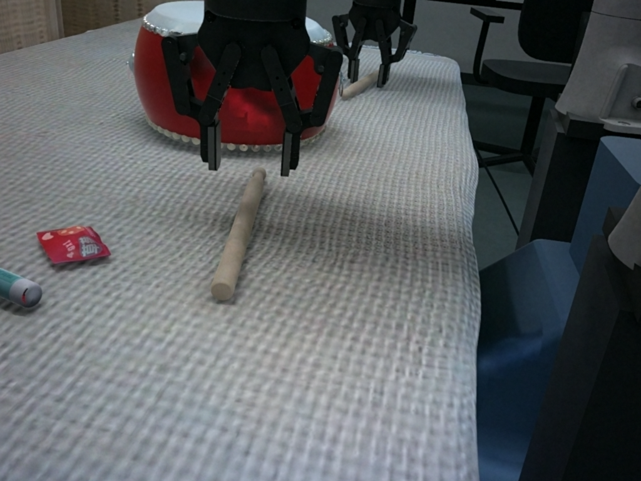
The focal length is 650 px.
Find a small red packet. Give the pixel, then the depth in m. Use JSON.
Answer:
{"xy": [68, 246], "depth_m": 0.466}

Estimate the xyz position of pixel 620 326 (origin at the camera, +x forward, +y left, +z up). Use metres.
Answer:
(0.485, -0.223, -0.064)

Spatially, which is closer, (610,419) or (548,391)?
(610,419)

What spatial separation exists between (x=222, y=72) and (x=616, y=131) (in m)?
0.616

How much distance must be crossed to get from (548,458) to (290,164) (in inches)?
14.57

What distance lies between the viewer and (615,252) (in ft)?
1.705

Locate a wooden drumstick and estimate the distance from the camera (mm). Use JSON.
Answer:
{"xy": [240, 244], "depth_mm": 481}

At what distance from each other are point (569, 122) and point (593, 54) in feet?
0.327

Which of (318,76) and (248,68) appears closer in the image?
(248,68)

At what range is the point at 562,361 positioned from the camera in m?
0.632

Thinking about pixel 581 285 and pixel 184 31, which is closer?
pixel 581 285

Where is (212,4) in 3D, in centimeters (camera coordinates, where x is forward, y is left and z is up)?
(45.5, 7.6, 16.5)

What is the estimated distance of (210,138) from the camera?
51.2cm

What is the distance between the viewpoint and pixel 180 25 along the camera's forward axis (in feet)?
2.181

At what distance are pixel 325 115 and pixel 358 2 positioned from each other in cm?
55.5

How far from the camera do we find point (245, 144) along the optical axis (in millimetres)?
697

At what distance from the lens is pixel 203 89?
2.163 ft

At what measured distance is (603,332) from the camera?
1.677 feet

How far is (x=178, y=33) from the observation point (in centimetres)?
49.7
